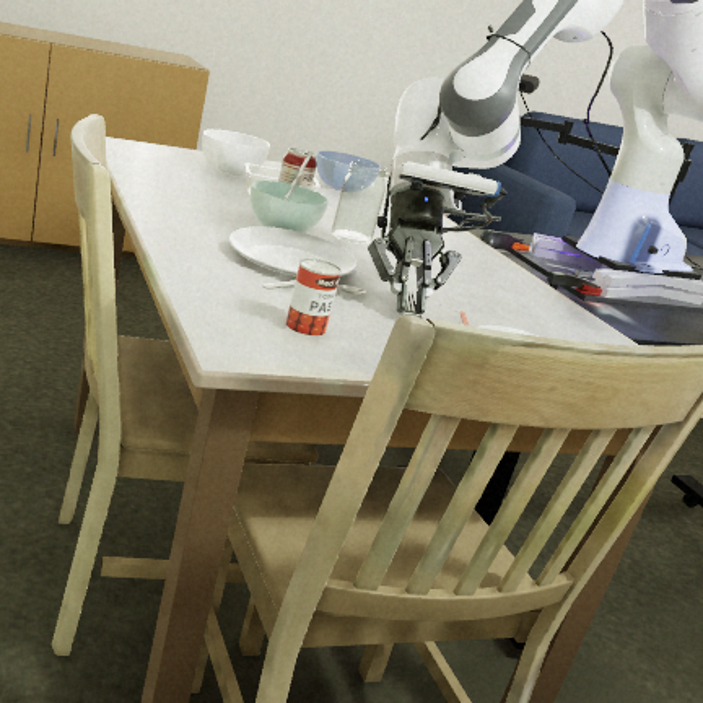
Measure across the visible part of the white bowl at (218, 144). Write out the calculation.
Real size ≈ 13.7 cm
Opposite edges: (202, 148), (265, 161)
Apparent size = √((265 − 202)² + (161 − 148)²) = 64 px
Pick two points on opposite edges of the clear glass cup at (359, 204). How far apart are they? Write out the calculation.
Real size ≈ 15.1 cm
Opposite edges: (350, 242), (370, 163)
Apparent size = √((370 − 350)² + (242 − 163)²) = 81 px
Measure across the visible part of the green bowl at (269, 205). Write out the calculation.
Real size ≈ 12.9 cm
Opposite edges: (250, 201), (325, 212)
Apparent size = √((325 − 250)² + (212 − 201)²) = 76 px
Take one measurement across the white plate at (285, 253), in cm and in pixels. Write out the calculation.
Real size ≈ 20.5 cm
Opposite edges: (229, 240), (356, 265)
Apparent size = √((356 − 229)² + (265 − 240)²) = 129 px
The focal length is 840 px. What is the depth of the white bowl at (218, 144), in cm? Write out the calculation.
Distance from the camera = focal length × real size / apparent size = 840 × 13.7 / 64 = 179.8 cm
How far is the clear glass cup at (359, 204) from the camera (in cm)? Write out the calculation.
Distance from the camera = focal length × real size / apparent size = 840 × 15.1 / 81 = 156.6 cm
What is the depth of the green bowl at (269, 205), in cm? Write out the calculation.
Distance from the camera = focal length × real size / apparent size = 840 × 12.9 / 76 = 142.6 cm
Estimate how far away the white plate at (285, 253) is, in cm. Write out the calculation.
Distance from the camera = focal length × real size / apparent size = 840 × 20.5 / 129 = 133.5 cm
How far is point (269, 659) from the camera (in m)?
1.05
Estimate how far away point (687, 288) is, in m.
1.62
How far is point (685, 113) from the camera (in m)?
1.51
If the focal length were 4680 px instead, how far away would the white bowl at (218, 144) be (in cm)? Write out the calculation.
Distance from the camera = focal length × real size / apparent size = 4680 × 13.7 / 64 = 1001.8 cm
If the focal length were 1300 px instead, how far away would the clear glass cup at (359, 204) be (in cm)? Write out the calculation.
Distance from the camera = focal length × real size / apparent size = 1300 × 15.1 / 81 = 242.3 cm
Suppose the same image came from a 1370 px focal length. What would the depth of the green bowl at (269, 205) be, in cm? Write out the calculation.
Distance from the camera = focal length × real size / apparent size = 1370 × 12.9 / 76 = 232.5 cm
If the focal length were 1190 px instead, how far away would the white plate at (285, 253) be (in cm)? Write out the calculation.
Distance from the camera = focal length × real size / apparent size = 1190 × 20.5 / 129 = 189.1 cm
